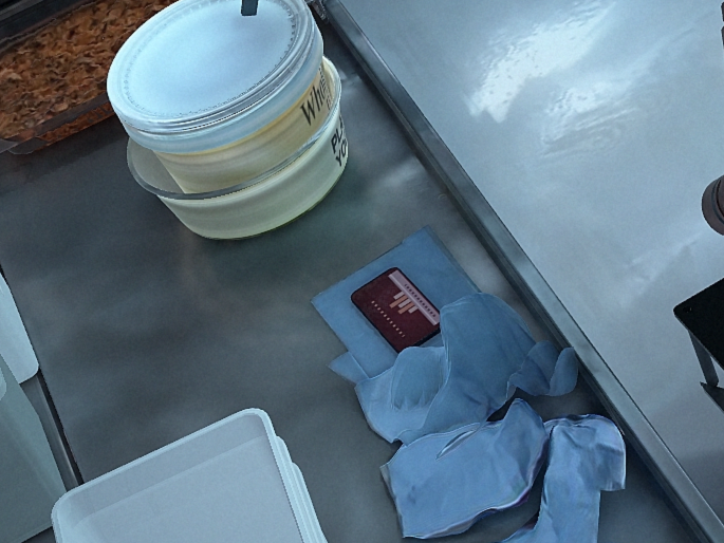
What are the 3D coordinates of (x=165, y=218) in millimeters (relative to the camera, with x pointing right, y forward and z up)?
(-269, 2969, 73)

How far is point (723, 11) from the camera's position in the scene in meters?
2.220

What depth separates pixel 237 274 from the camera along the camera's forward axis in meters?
2.828

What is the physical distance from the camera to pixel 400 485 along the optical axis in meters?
2.449

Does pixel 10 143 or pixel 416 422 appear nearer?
pixel 416 422

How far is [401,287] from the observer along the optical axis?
2683 mm

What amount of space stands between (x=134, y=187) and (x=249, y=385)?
1.614 ft

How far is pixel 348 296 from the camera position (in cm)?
271.7

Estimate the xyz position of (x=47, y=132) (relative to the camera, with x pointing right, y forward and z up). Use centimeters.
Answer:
(-45.8, 315.9, 20.2)

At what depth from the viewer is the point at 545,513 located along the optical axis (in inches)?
91.43

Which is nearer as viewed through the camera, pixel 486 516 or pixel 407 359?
pixel 486 516

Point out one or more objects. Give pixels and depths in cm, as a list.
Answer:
- crumpled blue paper towel (461,498): 240.2 cm
- low yogurt tub (231,219): 283.7 cm
- white round bucket lid (155,79): 282.9 cm
- steel tray (20,0): 339.9 cm

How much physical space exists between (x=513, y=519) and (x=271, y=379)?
429 millimetres

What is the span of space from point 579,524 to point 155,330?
29.28 inches

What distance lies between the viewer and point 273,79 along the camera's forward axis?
2.721 m

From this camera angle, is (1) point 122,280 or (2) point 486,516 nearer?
(2) point 486,516

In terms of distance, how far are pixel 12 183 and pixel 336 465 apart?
0.876 m

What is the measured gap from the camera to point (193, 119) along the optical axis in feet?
8.917
